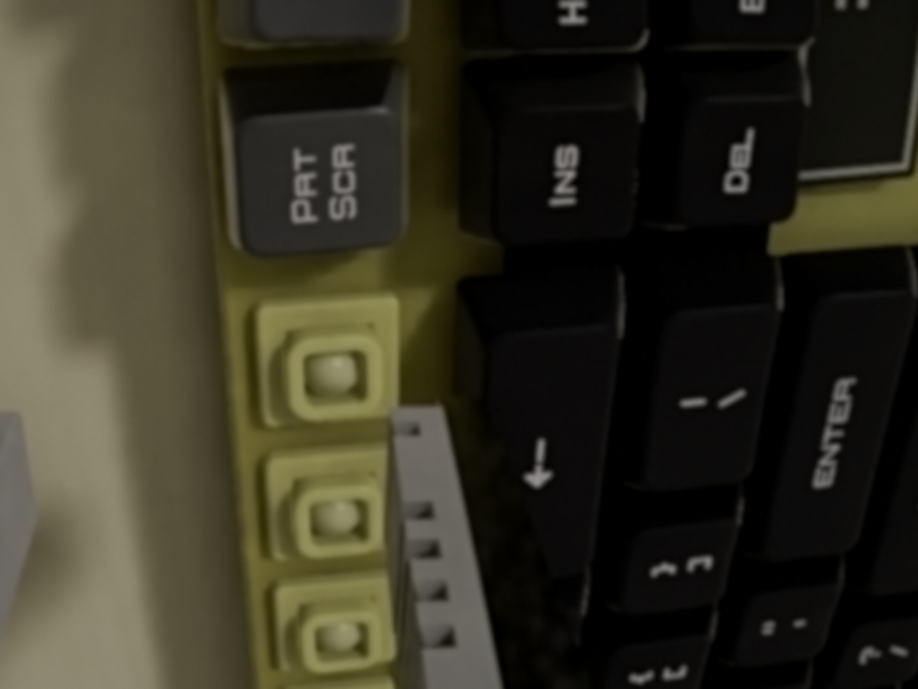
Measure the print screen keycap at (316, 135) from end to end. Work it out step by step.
True span ≈ 1.8 cm
Endpoints: (312, 61), (324, 254)
Span in the image = √((324 − 312)² + (254 − 61)²) = 193 px
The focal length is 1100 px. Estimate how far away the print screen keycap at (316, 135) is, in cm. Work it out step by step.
Distance from the camera = focal length × true span / span in the image = 1100 × 1.8 / 193 = 10.3 cm
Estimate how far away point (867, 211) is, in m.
0.118
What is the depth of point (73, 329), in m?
0.136
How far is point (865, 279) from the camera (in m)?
0.113
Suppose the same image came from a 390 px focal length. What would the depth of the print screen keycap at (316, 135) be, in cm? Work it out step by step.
Distance from the camera = focal length × true span / span in the image = 390 × 1.8 / 193 = 3.6 cm
